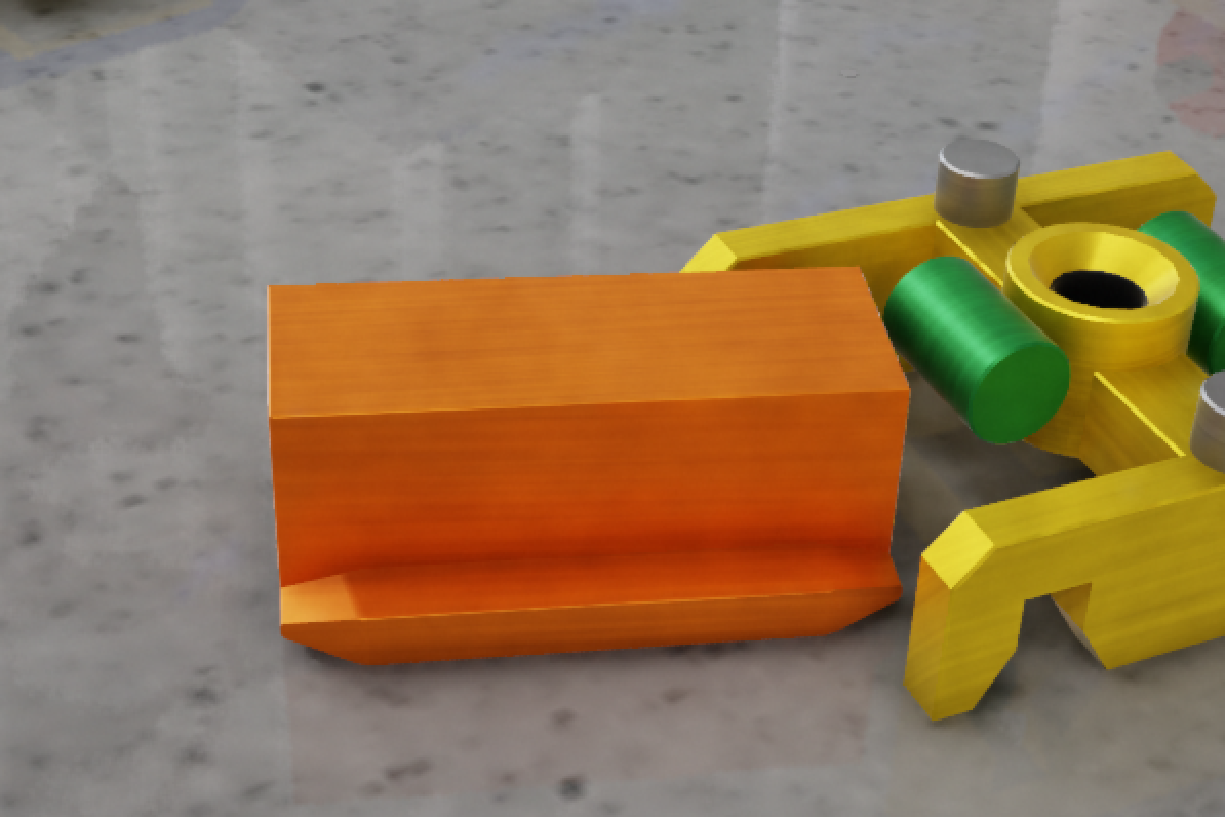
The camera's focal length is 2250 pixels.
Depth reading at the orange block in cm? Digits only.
21.4
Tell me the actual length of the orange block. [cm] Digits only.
6.0
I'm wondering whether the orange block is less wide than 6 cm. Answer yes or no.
yes
